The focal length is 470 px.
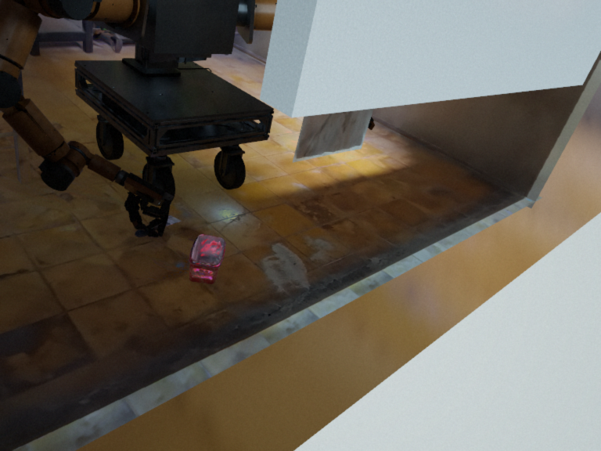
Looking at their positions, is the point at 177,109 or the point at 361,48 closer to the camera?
the point at 361,48

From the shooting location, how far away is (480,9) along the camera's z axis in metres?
1.043

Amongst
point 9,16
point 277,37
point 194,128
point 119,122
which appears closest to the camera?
point 277,37

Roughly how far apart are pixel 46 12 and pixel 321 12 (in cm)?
92.8

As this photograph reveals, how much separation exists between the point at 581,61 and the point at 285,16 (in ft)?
4.773

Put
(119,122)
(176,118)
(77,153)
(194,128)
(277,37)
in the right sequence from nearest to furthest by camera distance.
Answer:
(277,37), (77,153), (176,118), (119,122), (194,128)

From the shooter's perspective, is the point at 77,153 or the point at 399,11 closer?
the point at 399,11

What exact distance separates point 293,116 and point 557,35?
1.087 meters

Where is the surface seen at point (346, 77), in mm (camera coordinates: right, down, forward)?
(82, -264, 844)

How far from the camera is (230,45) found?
1.822 m

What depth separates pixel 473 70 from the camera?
1.169 metres

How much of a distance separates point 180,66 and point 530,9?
142.8 centimetres

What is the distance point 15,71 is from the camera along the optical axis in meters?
1.274

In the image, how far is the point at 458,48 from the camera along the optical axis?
1.065m

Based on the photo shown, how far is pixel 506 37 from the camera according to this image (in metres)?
1.205

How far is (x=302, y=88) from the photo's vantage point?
2.564 feet

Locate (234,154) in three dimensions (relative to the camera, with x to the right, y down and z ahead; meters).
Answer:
(-0.273, -0.293, 1.958)

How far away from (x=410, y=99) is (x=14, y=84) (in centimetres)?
101.8

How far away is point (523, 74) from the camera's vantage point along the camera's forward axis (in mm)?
1412

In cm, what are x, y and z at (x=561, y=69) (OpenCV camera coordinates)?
(89.1, -53.3, 161.9)

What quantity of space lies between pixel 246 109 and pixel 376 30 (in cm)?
104.6

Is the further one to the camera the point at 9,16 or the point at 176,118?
the point at 176,118

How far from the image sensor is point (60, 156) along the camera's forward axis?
1350mm
